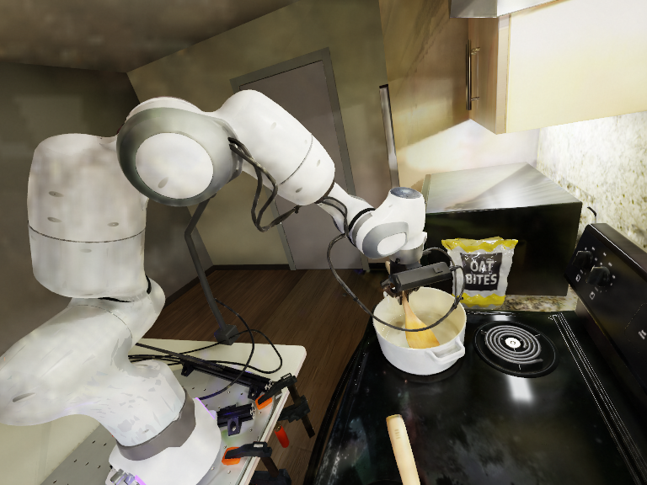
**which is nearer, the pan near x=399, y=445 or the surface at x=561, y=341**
The pan near x=399, y=445.

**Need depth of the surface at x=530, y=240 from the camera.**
0.794 metres.

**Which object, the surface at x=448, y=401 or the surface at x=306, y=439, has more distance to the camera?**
The surface at x=306, y=439.

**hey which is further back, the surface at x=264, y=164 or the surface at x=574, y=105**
The surface at x=574, y=105.

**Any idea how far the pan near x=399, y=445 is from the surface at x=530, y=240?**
0.712 metres.

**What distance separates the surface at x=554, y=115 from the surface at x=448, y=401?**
0.686 metres.

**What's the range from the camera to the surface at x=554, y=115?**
0.547 metres.

